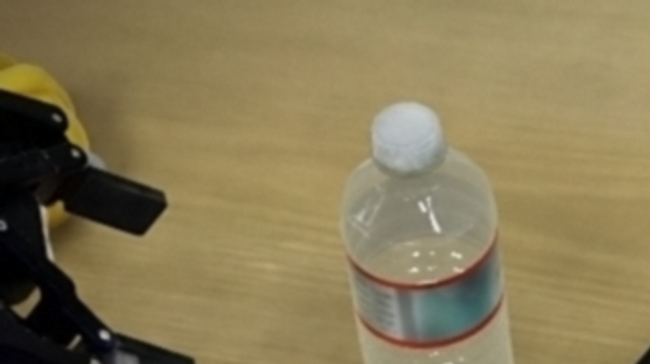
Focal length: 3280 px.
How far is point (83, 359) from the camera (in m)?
1.218
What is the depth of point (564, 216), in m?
1.641
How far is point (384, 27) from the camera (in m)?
1.739
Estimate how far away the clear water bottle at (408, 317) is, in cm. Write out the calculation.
Actual size ≈ 6.3 cm
Opposite edges: (356, 323), (506, 306)
Size in pixels = √((506 − 356)² + (323 − 306)²) = 151 px
Depth = focal length × actual size ÷ size in pixels = 3280 × 6.3 ÷ 151 = 136.8 cm
